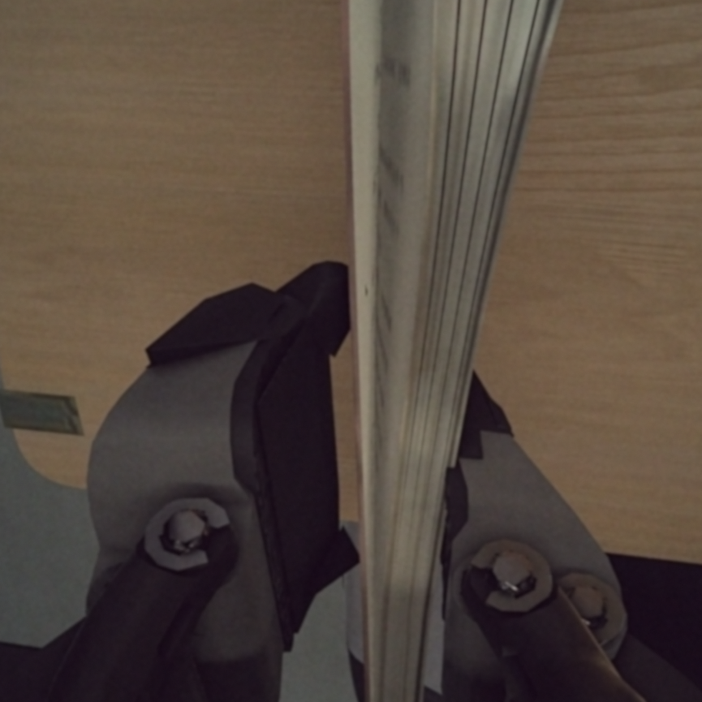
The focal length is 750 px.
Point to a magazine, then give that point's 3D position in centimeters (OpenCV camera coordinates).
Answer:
(452,98), at (1.4, -3.6, 10.7)

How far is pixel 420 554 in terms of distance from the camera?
11.1 cm

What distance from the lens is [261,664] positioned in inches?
3.82

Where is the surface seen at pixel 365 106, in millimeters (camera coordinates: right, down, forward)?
(2, -30, 93)

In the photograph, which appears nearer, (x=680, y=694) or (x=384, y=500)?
(x=680, y=694)

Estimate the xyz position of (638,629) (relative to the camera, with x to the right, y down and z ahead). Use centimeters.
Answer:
(25.3, 24.5, 66.3)

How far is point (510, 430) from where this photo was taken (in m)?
0.11

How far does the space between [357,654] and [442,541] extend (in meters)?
0.74

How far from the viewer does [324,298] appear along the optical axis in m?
0.10

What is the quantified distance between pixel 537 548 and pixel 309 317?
0.04 meters

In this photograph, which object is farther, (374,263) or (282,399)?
(374,263)

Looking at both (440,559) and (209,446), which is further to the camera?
(440,559)

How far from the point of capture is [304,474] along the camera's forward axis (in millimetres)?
110

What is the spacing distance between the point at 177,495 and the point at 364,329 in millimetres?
33

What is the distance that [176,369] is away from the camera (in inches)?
3.55

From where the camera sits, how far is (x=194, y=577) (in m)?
0.08

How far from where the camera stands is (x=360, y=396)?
0.10 metres

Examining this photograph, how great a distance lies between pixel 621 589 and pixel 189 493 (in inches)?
26.72
